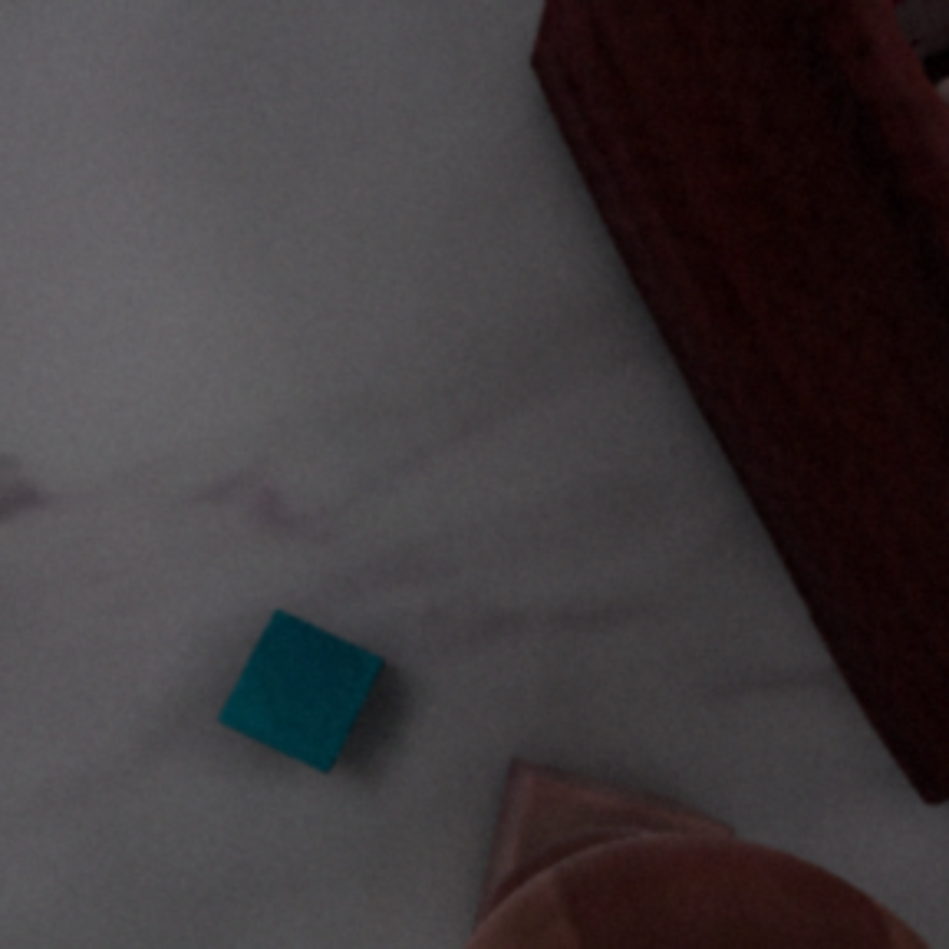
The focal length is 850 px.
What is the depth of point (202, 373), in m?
0.334
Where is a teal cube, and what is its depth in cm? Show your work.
Position in the image: (304, 703)
Opposite edges: (273, 747), (331, 632)
Apparent size = sqrt((331 - 273)**2 + (747 - 632)**2) = 129 px
True size ~ 3.9 cm
Distance = focal length * true size / apparent size = 850 * 3.9 / 129 = 25.7 cm
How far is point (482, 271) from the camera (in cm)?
34.4
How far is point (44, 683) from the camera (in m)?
0.308
